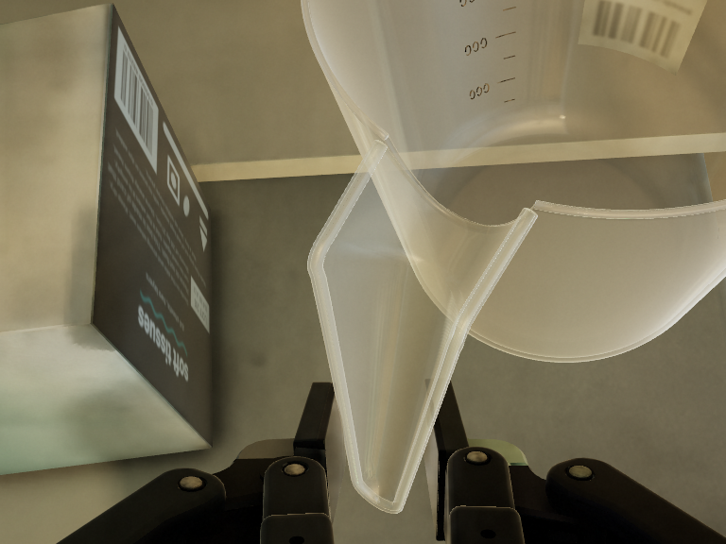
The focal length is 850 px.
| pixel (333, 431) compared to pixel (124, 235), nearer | pixel (333, 431) |
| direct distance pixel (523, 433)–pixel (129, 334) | 14.4 cm |
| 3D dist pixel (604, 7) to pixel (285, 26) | 17.0 cm |
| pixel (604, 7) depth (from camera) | 26.5 cm |
